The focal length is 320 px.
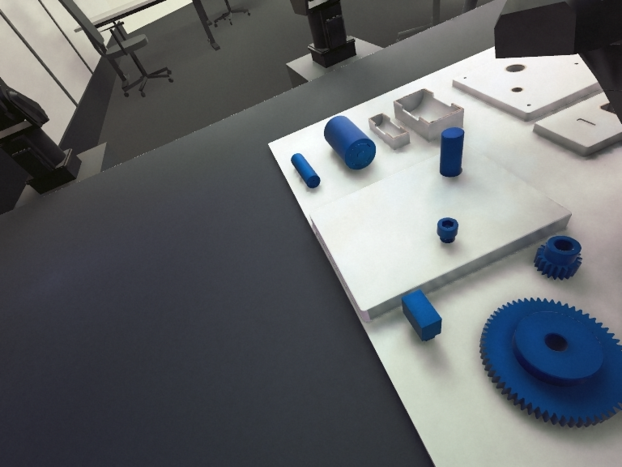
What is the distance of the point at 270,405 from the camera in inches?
7.59

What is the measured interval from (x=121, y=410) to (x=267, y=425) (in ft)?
0.355

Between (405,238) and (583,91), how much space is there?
0.795ft

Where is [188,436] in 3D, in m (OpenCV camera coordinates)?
(-0.075, 0.123, 0.193)

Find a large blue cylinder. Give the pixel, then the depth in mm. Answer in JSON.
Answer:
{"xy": [344, 145], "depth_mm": 299}

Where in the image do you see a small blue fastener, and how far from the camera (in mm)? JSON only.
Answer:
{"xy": [447, 235], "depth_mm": 205}

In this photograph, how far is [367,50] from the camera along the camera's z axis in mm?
544

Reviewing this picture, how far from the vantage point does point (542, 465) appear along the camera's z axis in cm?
14.0

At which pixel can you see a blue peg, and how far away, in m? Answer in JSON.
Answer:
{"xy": [454, 157], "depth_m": 0.242}

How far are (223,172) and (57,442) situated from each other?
0.942 feet

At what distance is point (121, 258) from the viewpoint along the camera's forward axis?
1.081 feet

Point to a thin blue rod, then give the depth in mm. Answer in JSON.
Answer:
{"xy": [313, 176], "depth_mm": 303}

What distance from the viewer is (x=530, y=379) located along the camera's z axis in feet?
0.504

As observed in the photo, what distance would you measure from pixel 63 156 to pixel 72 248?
0.733 feet

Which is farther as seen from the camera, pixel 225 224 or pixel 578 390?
pixel 225 224

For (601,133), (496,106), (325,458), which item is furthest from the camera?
(496,106)

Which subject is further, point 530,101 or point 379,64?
point 379,64

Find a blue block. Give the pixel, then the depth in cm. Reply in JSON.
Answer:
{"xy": [419, 318], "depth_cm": 17.1}

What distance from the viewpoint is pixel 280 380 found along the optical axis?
20.1cm

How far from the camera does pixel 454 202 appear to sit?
23.6 centimetres

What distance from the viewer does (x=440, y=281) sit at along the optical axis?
204mm

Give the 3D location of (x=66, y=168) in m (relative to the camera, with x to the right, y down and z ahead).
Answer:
(-0.375, -0.100, 0.488)

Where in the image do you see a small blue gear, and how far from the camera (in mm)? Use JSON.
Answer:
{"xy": [565, 253], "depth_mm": 180}
